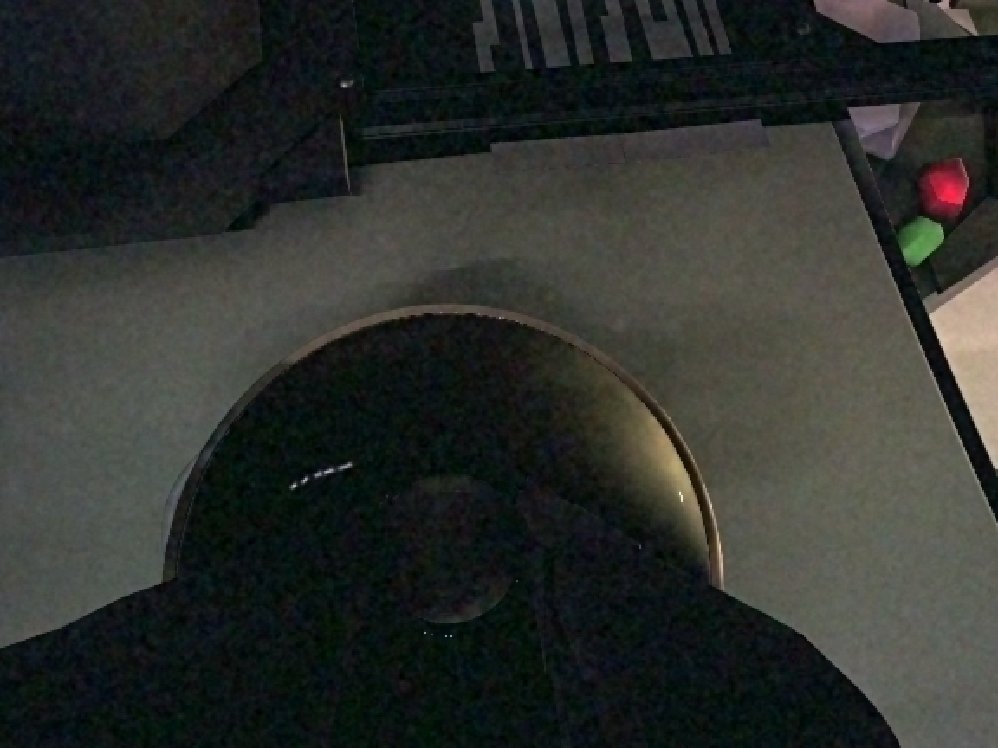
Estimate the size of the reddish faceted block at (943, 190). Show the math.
Actual span ≈ 4.6 cm
Endpoints: (934, 163), (952, 218)
Apparent span = √((952 − 934)² + (218 − 163)²) = 58 px
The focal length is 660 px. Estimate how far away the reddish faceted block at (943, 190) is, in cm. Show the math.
Distance from the camera = focal length × actual span / apparent span = 660 × 4.6 / 58 = 52.3 cm
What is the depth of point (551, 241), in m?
0.277
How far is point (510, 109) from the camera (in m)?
0.283
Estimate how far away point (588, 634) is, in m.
0.073
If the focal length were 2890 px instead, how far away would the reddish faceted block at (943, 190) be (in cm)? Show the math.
Distance from the camera = focal length × actual span / apparent span = 2890 × 4.6 / 58 = 229.2 cm
